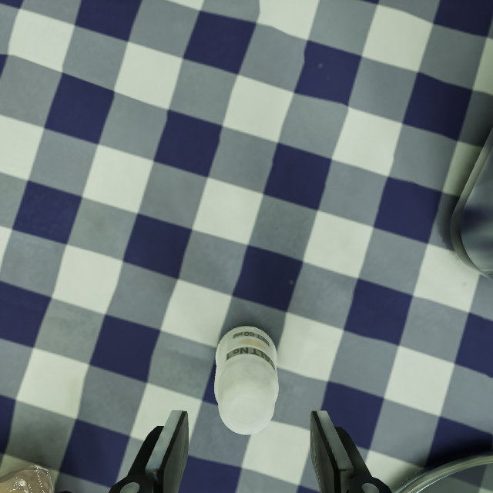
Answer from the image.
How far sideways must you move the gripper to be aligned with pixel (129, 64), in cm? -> Close to 9.0 cm left.
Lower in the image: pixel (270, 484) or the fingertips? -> In the image, pixel (270, 484) appears lower than the fingertips.
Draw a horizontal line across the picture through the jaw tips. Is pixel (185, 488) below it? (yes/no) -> Yes.
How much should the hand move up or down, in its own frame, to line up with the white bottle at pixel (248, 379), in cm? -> Go 1.5 cm up.
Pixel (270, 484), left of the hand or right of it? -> Pixel (270, 484)? right.
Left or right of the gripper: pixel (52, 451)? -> Left, as far as I can tell.
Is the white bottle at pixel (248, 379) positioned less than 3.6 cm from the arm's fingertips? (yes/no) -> Yes.
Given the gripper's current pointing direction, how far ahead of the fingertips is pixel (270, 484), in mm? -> 81 mm more.
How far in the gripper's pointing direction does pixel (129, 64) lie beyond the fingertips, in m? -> About 0.080 m, forward only.
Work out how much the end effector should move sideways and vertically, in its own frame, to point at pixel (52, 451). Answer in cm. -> Go 14.5 cm left and 6.8 cm down.
